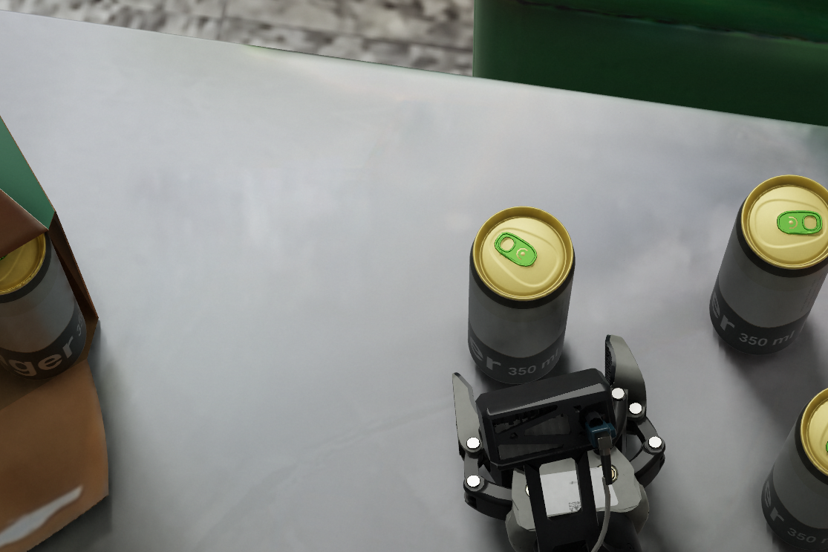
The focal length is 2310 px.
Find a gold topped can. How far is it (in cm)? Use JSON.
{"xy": [512, 281], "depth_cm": 123.0}
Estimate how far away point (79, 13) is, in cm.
240.4
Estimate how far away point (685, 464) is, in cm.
135.0
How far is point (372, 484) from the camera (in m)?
1.353
